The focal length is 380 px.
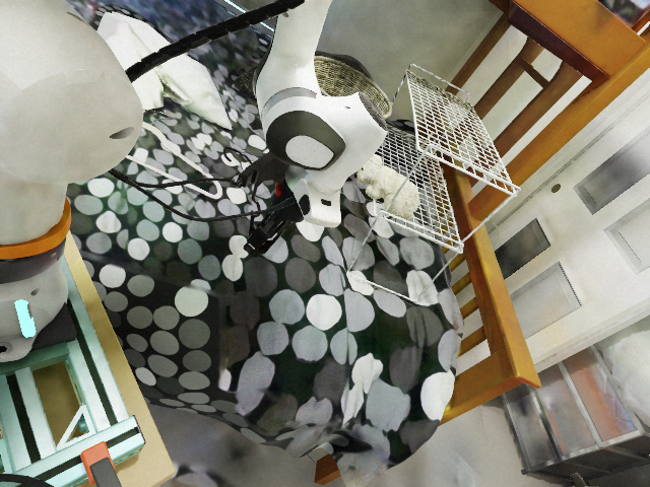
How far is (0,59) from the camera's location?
205 mm

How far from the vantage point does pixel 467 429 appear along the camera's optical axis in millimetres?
1857

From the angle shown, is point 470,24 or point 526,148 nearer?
point 526,148

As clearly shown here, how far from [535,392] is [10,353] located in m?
2.191

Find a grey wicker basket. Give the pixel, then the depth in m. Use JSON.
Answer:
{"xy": [318, 62], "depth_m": 1.100}

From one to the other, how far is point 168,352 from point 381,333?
47.9 cm

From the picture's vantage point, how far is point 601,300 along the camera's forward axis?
60.86 inches

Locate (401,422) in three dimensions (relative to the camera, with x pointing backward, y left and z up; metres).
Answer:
(-0.925, -0.189, -0.441)

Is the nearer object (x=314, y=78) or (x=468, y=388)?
(x=314, y=78)

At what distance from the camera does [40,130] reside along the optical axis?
21.7 centimetres

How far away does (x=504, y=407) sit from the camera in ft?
6.724

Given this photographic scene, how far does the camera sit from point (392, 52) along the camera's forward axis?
193.4 cm

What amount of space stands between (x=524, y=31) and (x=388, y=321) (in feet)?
4.382

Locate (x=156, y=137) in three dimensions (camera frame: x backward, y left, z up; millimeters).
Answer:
(-889, 398, 251)

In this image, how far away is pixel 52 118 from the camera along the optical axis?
0.710 ft

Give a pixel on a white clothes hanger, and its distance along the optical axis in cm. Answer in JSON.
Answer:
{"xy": [172, 149], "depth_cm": 88.2}

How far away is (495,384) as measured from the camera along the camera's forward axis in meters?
0.825

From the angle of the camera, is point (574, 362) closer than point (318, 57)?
No

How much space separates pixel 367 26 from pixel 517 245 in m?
1.425
